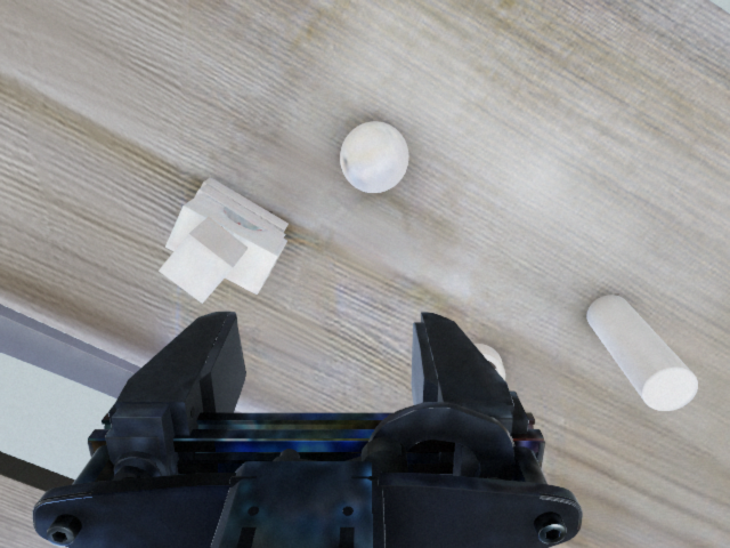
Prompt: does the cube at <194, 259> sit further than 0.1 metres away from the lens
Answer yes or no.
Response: yes

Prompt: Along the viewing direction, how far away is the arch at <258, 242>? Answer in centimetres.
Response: 30.4

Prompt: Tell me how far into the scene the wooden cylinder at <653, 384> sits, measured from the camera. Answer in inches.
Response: 11.2

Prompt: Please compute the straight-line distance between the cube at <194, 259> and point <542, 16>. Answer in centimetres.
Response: 24.1

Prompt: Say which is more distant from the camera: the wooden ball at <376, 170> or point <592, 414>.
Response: point <592, 414>

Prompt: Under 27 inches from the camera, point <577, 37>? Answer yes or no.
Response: yes

